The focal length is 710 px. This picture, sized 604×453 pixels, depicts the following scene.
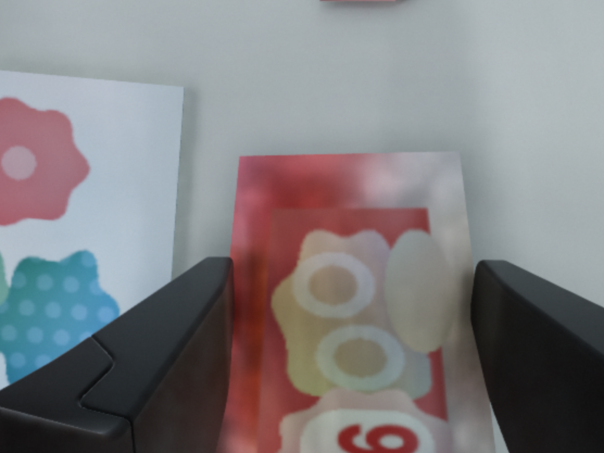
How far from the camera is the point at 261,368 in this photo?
0.111m

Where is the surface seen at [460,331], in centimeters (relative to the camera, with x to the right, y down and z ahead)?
(2.5, 1.6, 11.2)

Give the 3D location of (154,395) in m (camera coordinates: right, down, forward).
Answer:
(-0.014, 0.016, 0.065)

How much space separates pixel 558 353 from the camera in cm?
8.2

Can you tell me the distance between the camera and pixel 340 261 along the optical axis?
0.358 feet

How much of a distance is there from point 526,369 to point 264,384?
0.132 ft

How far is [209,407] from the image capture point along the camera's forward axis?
8.9 cm

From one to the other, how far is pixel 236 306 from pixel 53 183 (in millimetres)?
50

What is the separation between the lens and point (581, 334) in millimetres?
79

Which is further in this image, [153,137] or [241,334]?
[153,137]

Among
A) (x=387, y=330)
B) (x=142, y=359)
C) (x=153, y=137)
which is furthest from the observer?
(x=153, y=137)

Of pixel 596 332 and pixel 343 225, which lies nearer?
pixel 596 332

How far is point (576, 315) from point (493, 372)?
0.019m

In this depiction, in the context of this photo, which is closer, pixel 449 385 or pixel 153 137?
pixel 449 385

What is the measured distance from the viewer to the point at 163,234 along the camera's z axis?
13.9cm

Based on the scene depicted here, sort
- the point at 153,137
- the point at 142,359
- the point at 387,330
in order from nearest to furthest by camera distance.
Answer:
the point at 142,359 → the point at 387,330 → the point at 153,137

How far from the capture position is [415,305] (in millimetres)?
110

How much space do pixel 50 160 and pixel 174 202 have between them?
0.083 feet

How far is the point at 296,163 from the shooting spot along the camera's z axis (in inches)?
4.38

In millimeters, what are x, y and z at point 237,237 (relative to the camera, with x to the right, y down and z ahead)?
(-10, 2, 112)

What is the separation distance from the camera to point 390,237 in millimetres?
110

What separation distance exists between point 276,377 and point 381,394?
0.016 meters
